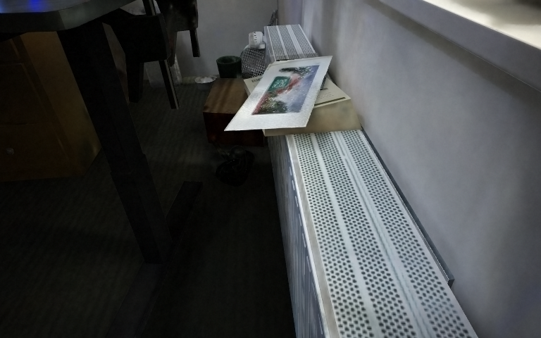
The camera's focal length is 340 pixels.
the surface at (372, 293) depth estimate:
29.6 centimetres.
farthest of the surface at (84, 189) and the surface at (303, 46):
The surface at (84, 189).
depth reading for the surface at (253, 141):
151.8 centimetres.
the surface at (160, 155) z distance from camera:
151.2 centimetres.
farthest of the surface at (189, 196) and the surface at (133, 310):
The surface at (189, 196).
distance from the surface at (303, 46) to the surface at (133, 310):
77.2 centimetres.
